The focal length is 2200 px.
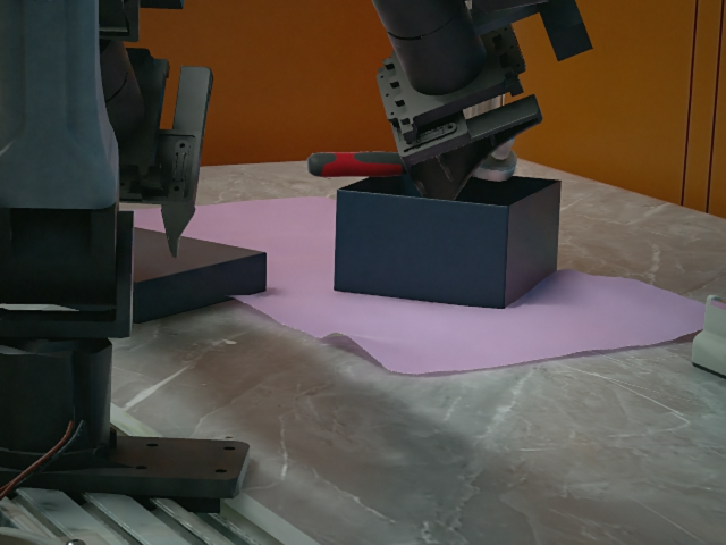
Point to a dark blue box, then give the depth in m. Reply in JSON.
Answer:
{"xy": [448, 256], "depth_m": 1.501}

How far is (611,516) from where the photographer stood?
3.526ft

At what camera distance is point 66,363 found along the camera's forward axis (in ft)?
3.552

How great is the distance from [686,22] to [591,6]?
6.11 inches

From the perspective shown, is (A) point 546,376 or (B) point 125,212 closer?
(B) point 125,212

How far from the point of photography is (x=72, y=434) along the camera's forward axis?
3.580 ft

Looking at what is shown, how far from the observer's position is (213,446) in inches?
44.88

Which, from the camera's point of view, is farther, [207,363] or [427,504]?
[207,363]

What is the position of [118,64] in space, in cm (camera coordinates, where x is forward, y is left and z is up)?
(129.2, 14.3, 12.2)

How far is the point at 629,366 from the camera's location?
136.7 centimetres

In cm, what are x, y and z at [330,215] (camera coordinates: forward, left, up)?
(181.5, 2.7, 4.7)

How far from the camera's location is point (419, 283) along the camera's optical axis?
59.55 inches

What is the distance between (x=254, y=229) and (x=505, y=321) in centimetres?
35.3

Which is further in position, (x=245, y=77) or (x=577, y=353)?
(x=245, y=77)

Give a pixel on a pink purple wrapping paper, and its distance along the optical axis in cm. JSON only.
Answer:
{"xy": [414, 337], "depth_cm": 141.4}

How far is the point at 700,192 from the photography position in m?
1.947

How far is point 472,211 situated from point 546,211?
0.094 metres

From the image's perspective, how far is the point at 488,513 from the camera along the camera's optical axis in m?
1.072

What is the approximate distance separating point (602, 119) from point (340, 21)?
27.4 cm
